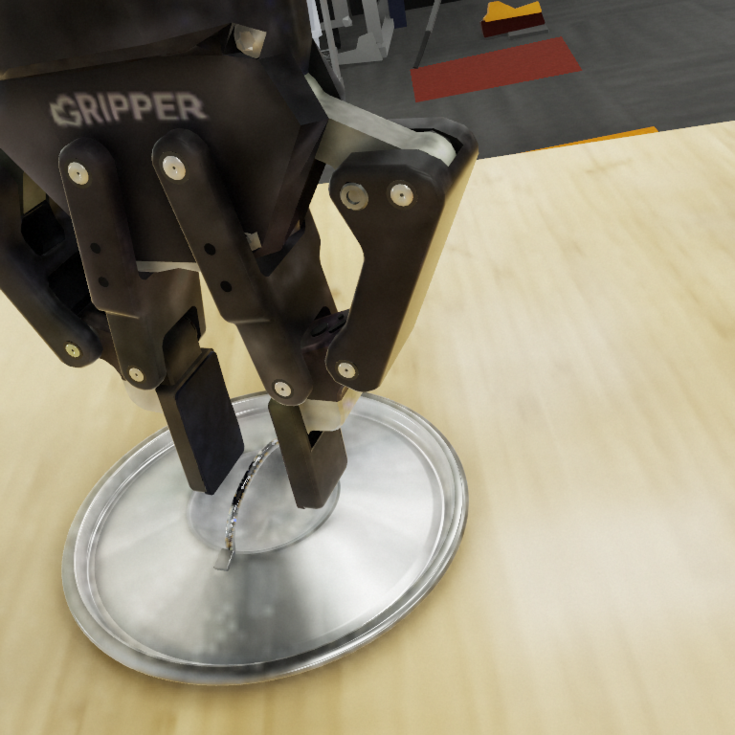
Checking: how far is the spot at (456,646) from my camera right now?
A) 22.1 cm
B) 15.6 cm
A
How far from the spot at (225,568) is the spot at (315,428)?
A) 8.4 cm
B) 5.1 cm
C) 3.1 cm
B
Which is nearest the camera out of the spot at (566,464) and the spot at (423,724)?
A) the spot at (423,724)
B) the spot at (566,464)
A
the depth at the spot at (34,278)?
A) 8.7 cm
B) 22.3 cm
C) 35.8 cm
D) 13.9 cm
B
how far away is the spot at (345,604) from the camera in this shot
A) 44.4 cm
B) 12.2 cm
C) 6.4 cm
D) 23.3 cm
D
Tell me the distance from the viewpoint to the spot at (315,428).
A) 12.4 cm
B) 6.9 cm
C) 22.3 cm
C
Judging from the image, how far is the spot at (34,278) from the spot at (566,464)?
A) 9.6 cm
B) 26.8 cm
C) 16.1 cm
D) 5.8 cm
C
